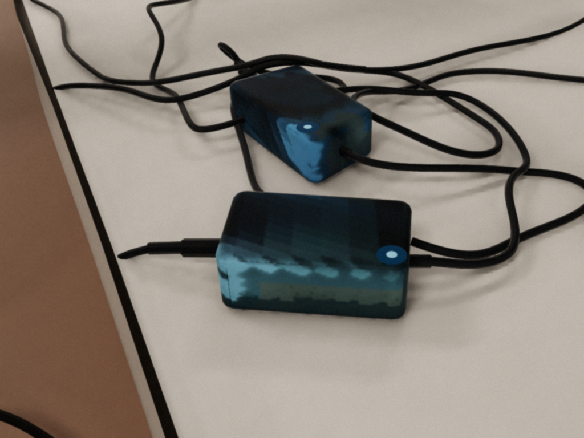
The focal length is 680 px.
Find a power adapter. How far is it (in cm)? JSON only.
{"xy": [315, 124], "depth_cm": 37.2}
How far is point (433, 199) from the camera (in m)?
0.362
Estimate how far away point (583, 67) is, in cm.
48.3
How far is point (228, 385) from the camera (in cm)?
26.7
